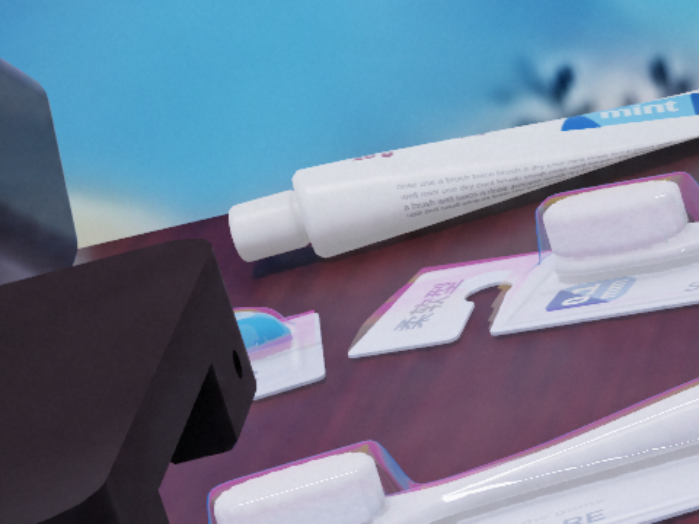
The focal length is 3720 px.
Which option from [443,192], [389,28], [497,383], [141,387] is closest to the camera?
[141,387]

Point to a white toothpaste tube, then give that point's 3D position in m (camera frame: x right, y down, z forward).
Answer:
(425, 194), at (0.015, -0.013, 0.724)

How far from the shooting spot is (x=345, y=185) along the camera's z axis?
28.58 inches

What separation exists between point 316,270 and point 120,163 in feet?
0.281

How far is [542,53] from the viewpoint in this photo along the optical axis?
0.766 m

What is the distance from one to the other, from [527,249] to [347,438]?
0.284 feet

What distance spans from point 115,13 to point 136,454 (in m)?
0.522

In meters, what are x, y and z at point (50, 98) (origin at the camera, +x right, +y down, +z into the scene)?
(-0.064, -0.035, 0.794)

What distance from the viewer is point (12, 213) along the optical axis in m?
0.366

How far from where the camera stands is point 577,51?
76.4cm

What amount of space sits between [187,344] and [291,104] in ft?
1.621

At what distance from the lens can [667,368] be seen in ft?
2.000

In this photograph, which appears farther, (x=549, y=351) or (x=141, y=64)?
(x=141, y=64)

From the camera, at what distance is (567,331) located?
2.114 feet

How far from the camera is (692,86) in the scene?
76.1 cm

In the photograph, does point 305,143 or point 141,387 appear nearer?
point 141,387

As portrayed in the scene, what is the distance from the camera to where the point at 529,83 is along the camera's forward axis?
769 millimetres

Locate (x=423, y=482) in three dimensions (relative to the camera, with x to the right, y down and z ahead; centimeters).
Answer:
(1.2, 3.5, 59.3)
